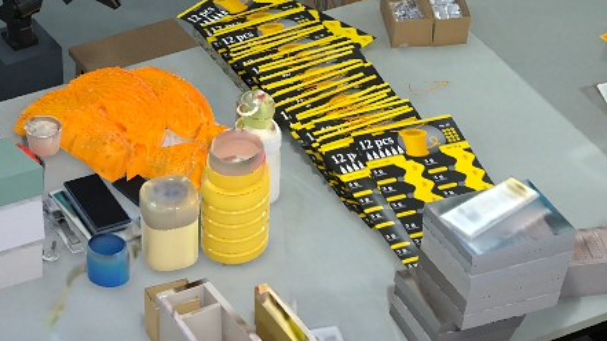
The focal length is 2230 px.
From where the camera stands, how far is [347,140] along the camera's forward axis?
4644mm

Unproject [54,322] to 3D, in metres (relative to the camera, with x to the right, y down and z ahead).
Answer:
(-0.475, 0.290, 4.246)

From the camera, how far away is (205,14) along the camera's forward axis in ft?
16.55

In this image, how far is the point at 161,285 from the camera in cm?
418.3

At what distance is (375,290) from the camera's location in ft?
14.27

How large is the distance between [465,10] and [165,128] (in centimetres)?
76.7

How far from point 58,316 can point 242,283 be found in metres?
0.37

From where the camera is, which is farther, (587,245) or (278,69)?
(278,69)

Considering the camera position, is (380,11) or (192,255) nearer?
(192,255)

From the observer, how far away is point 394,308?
167.92 inches

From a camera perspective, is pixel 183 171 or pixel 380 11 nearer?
pixel 183 171

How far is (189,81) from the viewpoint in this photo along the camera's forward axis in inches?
193.02

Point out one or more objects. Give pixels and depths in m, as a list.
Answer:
- yellow bottle [233,201]: 4.308 m

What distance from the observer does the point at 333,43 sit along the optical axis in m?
4.88

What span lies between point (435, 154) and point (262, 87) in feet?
1.33

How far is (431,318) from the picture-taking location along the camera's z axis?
13.518 ft

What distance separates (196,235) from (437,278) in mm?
513

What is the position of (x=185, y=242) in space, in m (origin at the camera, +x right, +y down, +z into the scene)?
(-0.230, 0.141, 4.342)
